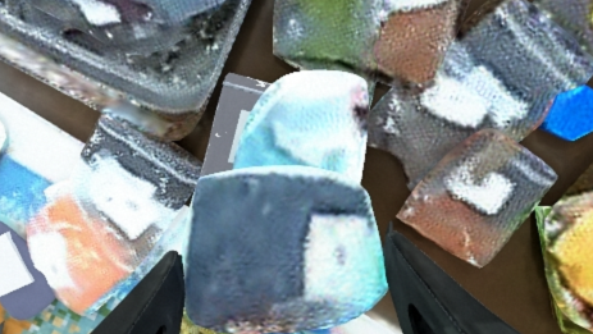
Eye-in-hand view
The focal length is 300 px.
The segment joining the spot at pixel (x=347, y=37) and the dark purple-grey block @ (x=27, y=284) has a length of 20 centimeters.
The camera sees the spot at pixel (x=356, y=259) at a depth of 10 centimeters.
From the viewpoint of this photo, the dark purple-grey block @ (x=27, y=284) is 15 centimeters away.
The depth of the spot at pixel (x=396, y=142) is 15 centimeters.
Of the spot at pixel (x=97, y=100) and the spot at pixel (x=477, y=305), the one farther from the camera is the spot at pixel (x=97, y=100).
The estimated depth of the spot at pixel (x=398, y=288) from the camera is 9 centimeters.
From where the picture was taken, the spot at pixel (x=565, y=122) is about 15 centimeters away.
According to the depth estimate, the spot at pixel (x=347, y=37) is 13 centimeters from the camera.
